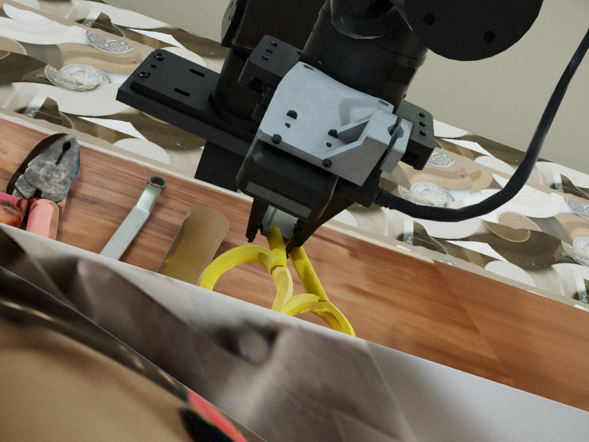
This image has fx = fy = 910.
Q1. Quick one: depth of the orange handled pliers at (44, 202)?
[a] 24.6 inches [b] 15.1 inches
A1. a

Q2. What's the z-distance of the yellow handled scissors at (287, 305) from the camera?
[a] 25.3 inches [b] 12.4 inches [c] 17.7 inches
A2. c

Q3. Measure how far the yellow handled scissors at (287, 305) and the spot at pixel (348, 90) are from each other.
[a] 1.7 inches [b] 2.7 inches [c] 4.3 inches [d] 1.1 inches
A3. c

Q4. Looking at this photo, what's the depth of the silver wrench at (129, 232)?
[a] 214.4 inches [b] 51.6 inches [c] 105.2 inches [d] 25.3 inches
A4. d

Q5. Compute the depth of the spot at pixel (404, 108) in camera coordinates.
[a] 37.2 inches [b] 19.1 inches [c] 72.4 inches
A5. b

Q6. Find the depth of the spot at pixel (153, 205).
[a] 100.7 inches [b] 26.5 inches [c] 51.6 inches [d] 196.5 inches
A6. b

